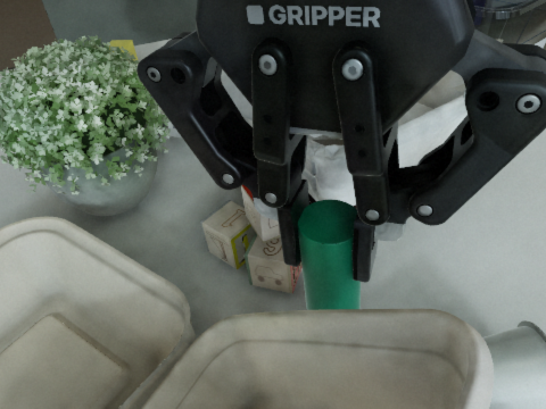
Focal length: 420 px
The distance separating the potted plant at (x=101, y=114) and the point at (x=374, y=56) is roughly 8.9 inches.
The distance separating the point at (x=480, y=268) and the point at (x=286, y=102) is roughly 8.4 inches.
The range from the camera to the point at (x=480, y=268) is 10.9 inches.
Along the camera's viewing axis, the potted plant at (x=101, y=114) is 11.3 inches out.
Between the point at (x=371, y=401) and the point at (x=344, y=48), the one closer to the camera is the point at (x=344, y=48).
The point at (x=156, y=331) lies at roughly 9.5 inches from the camera.
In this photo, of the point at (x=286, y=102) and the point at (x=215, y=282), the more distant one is the point at (x=215, y=282).
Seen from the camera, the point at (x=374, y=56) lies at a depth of 4.5 inches.
